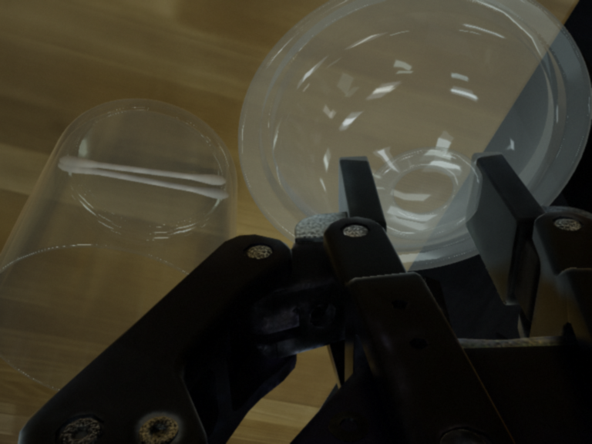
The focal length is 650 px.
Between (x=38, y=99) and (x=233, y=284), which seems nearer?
(x=233, y=284)

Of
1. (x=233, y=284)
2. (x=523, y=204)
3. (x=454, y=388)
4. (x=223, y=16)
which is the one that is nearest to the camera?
(x=454, y=388)

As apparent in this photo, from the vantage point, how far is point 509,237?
137 millimetres

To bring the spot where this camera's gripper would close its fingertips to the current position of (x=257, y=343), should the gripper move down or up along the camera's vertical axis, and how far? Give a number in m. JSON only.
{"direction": "down", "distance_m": 0.032}

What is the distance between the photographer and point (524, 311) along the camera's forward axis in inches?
5.28

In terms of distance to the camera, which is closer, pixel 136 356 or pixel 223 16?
pixel 136 356

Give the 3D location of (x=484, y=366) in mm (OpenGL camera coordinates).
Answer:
(27, -21, -93)

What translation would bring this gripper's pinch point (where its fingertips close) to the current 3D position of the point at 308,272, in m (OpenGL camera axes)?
(-0.029, -0.019, 0.045)

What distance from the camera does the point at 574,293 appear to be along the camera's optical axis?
9.7 centimetres

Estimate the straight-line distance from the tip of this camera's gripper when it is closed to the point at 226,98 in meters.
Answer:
0.136

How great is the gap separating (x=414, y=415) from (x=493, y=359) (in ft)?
0.080

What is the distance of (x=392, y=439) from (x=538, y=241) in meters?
0.056

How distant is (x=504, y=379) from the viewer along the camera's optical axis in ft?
0.297

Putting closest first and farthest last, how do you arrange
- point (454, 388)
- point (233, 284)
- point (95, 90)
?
point (454, 388)
point (233, 284)
point (95, 90)

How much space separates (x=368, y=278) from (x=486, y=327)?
5.053 feet

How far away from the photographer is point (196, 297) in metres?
0.105

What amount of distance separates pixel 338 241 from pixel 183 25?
17.1 centimetres

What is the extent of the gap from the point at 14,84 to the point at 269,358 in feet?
0.676

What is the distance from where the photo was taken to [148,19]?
25.7 centimetres

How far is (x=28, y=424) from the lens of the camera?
0.082m

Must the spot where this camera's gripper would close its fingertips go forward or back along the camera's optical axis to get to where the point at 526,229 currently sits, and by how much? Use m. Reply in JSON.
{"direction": "back", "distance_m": 0.036}

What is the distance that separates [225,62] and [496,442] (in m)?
0.224

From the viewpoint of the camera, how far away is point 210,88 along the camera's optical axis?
0.911 ft

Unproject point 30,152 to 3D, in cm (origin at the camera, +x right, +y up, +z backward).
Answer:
(-12.2, 3.2, -29.8)

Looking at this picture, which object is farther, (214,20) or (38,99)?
(38,99)

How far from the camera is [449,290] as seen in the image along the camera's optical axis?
4.810ft

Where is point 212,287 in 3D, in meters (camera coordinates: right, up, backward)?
(-0.014, -0.011, -0.108)
